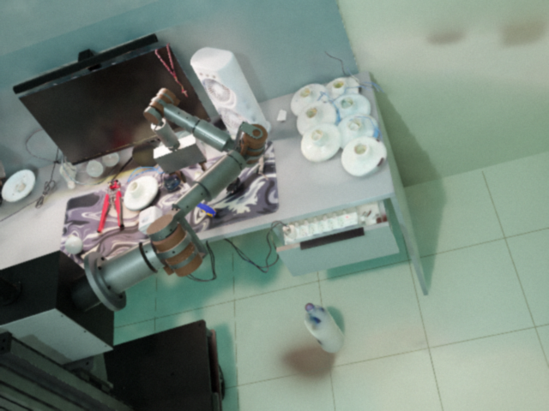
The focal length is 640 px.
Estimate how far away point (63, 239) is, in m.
2.24
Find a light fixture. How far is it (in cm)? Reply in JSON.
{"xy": [360, 105], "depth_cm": 209.6}
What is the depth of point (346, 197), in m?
1.94
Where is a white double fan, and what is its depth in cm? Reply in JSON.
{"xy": [217, 81], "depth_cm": 202.5}
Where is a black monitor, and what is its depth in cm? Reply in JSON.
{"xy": [117, 103], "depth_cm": 211.4}
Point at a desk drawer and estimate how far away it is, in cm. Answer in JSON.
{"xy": [332, 256], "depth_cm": 202.5}
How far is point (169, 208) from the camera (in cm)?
215.6
